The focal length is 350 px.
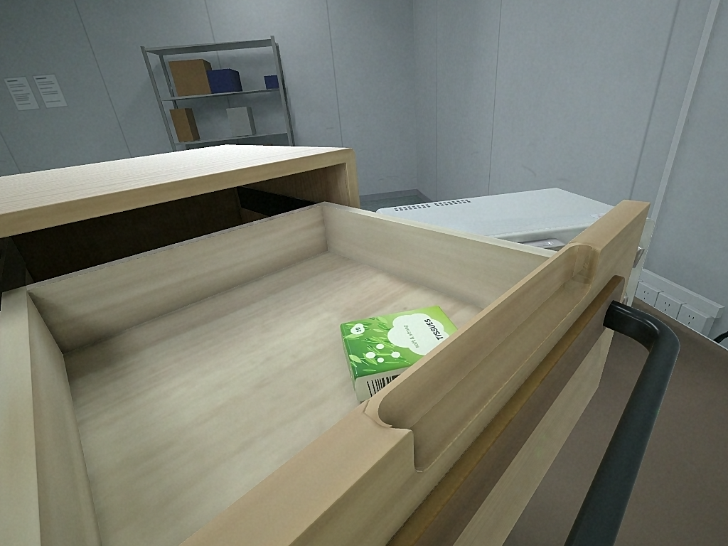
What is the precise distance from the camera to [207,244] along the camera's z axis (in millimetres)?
322

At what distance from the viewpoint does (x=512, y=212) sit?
56.1 centimetres

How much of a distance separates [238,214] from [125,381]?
18.20 inches

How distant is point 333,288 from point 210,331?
0.113 m

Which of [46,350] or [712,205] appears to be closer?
[46,350]

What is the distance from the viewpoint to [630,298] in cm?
53.7

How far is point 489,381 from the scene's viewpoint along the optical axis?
11.2 centimetres

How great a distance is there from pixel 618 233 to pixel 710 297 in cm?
140.7

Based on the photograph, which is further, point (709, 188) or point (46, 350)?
point (709, 188)

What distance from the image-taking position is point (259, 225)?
0.352 metres

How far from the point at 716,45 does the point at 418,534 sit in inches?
61.78

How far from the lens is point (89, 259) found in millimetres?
517

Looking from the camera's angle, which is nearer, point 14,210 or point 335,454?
point 335,454

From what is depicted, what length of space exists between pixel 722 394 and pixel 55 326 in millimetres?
718

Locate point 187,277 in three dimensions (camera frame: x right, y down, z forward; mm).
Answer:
(-162, 4, 317)

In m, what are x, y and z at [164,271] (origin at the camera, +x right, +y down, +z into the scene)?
(-0.174, -0.002, 0.302)

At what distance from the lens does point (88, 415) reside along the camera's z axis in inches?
8.22

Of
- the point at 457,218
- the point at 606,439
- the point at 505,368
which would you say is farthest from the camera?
the point at 457,218

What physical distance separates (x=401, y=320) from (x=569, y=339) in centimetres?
11.6

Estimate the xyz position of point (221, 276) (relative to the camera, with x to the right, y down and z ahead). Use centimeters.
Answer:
(-14.0, 0.4, 33.9)

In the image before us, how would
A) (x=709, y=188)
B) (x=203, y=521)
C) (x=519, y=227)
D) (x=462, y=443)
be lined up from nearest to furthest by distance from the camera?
(x=462, y=443)
(x=203, y=521)
(x=519, y=227)
(x=709, y=188)

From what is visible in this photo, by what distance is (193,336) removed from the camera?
276 millimetres

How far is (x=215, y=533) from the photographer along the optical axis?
5.7 centimetres
